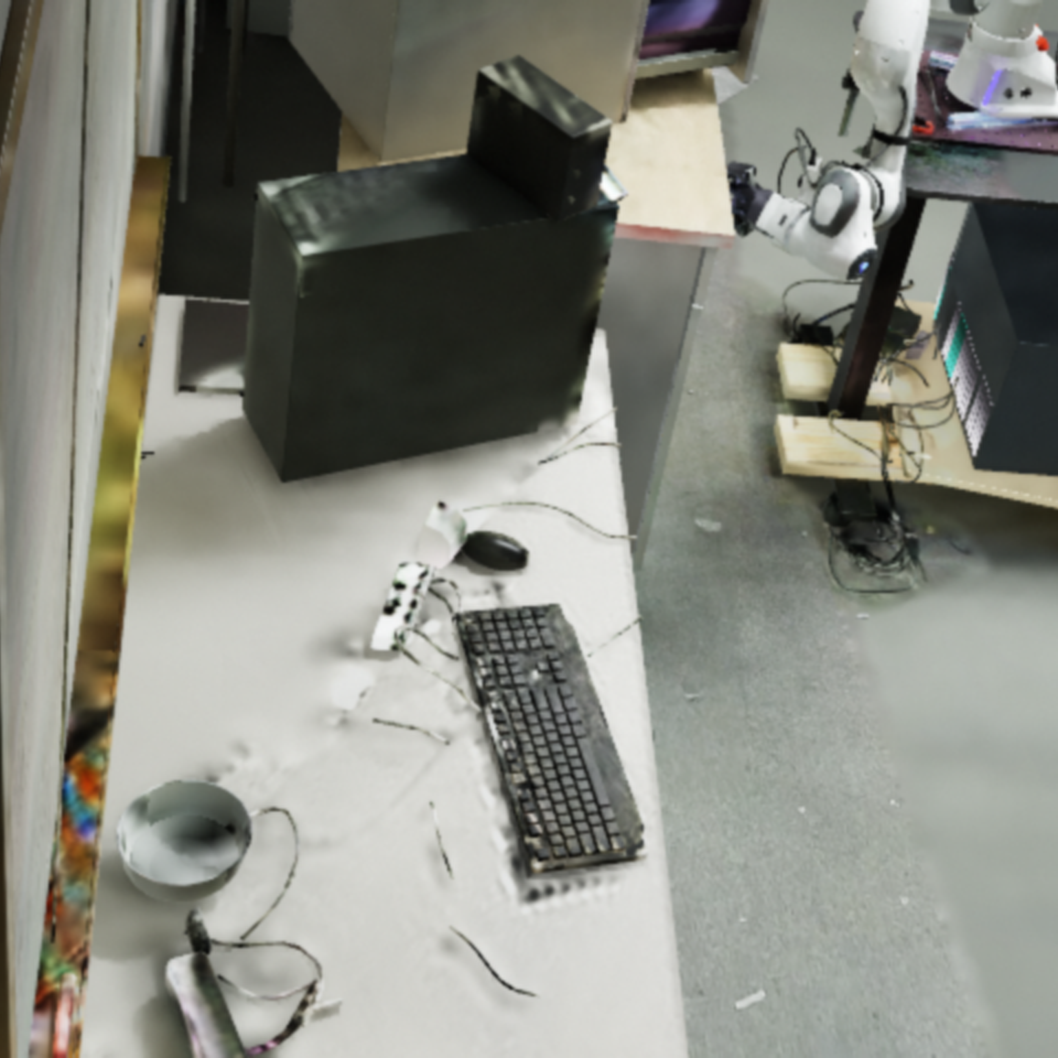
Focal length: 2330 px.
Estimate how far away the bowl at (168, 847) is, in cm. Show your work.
Physical span ≈ 16.2 cm
Edge pixels: (116, 840), (251, 840)
Apparent span = 251 − 116 = 135 px
Distance = focal length × physical span / apparent span = 2330 × 16.2 / 135 = 279.6 cm
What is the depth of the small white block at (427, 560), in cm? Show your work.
Physical span ≈ 22.3 cm
Edge pixels: (377, 649), (457, 509)
Apparent span = √((457 − 377)² + (649 − 509)²) = 161 px
Distance = focal length × physical span / apparent span = 2330 × 22.3 / 161 = 322.7 cm
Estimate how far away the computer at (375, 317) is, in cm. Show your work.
Physical span ≈ 52.6 cm
Edge pixels: (247, 335), (603, 286)
Apparent span = √((603 − 247)² + (335 − 286)²) = 359 px
Distance = focal length × physical span / apparent span = 2330 × 52.6 / 359 = 341.4 cm
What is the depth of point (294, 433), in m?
3.368
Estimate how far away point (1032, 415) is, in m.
4.579
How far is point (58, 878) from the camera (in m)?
2.591
